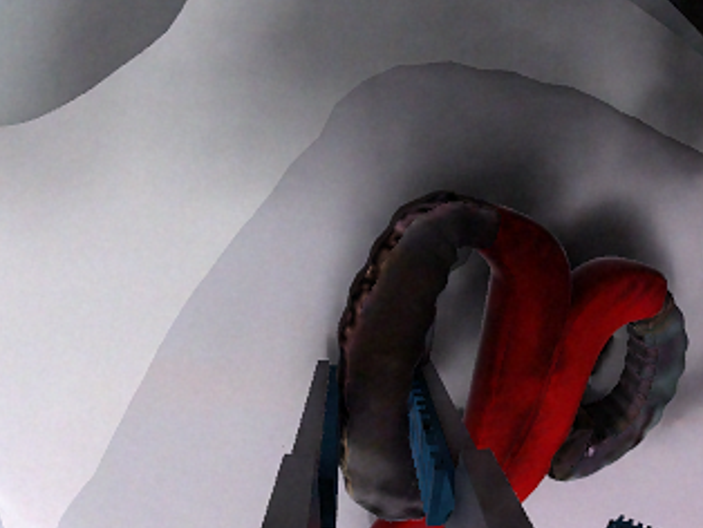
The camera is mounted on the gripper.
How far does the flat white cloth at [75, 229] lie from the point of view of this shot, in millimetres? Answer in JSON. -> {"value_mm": 118}
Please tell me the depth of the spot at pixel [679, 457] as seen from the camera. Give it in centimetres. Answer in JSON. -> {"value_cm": 13}
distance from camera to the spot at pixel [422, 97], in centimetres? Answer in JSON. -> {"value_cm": 11}
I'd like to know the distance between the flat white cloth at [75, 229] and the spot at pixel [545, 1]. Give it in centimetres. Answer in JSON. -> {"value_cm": 17}
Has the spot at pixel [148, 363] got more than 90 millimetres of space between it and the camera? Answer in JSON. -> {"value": true}
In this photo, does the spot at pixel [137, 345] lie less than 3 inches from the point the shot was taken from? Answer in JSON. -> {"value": false}
